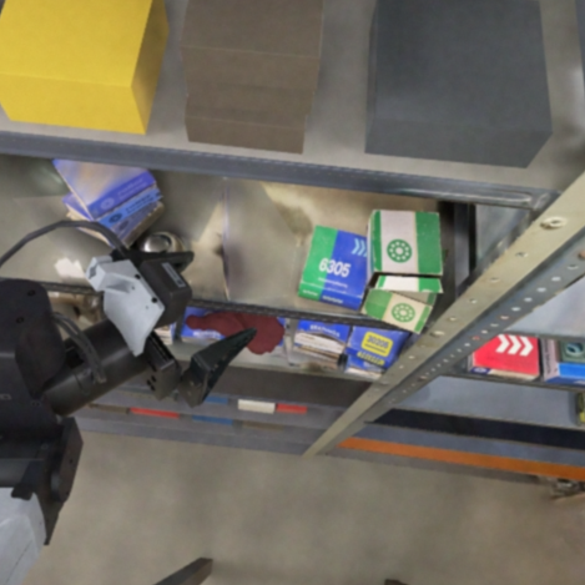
Given the spot at pixel column 368, row 297 and the spot at pixel column 16, row 546, the farther one from the lens is the spot at pixel column 368, row 297.
The spot at pixel column 271, row 418 sits 1384 mm from the camera.
Going straight from the spot at pixel column 164, row 60 to the spot at pixel column 485, row 159 covers 232 mm.
